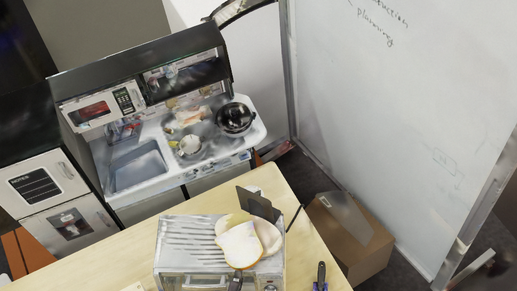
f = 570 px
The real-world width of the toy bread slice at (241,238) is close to 0.4 ft.
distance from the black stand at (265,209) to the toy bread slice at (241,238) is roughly 0.4 ft
